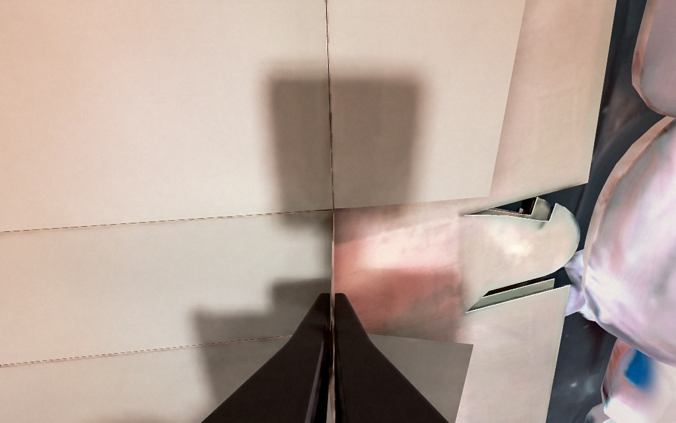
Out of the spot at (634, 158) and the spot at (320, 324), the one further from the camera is the spot at (634, 158).
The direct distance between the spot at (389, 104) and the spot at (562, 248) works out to 108 mm.
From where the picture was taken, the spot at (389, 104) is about 101 mm away.
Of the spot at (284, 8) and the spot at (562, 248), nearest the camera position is the spot at (284, 8).
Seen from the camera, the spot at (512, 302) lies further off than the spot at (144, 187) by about 61 mm.
